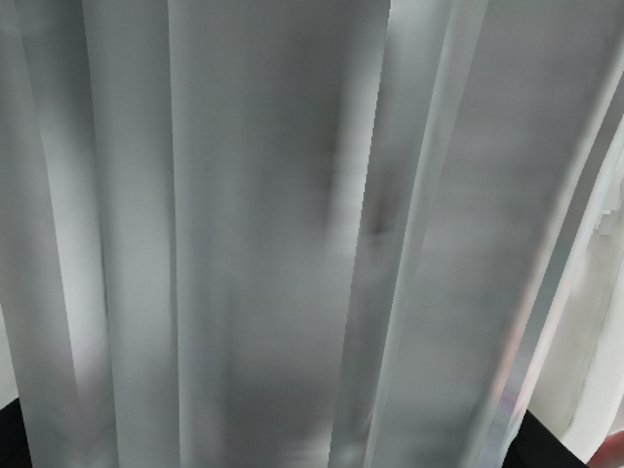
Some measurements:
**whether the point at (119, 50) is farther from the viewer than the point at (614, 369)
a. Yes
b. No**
b

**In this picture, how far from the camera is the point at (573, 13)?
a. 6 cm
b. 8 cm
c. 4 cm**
c

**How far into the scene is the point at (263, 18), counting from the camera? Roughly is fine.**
4 cm

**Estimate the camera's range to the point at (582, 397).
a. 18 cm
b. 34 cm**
b

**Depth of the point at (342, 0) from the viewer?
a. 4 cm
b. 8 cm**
a

